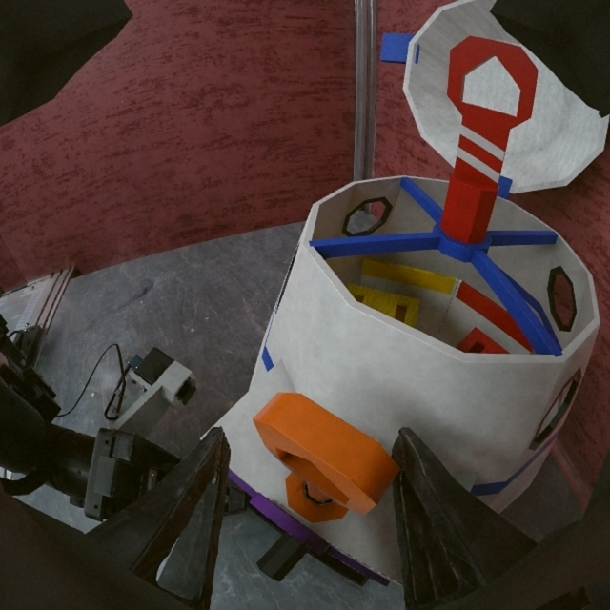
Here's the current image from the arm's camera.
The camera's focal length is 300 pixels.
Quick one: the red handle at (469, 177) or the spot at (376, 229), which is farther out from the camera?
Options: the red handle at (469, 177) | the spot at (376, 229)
the spot at (376, 229)

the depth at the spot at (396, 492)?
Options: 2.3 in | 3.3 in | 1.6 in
3.3 in

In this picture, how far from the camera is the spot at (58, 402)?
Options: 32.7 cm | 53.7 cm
32.7 cm

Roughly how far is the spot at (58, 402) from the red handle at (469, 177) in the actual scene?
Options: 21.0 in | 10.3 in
21.0 in

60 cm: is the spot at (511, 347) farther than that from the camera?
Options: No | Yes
No

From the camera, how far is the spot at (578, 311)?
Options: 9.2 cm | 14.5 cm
14.5 cm

